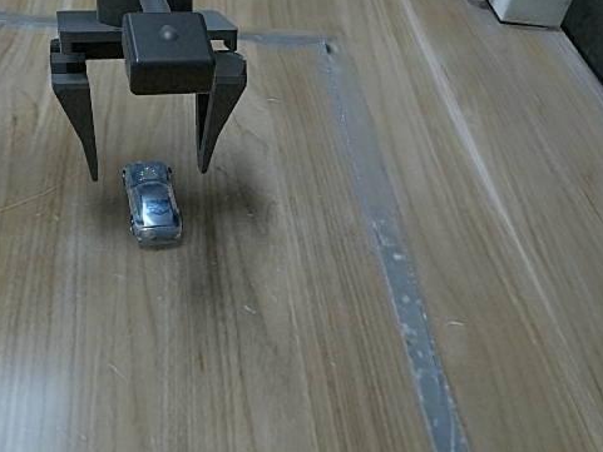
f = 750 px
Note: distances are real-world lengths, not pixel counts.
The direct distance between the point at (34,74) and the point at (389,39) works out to 34 cm.
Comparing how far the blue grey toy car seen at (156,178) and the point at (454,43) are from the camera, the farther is the point at (454,43).
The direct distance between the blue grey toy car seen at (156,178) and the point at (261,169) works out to 9 cm.
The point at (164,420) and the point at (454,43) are 50 cm apart.
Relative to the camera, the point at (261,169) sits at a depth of 57 cm.
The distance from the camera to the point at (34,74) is 61 cm.
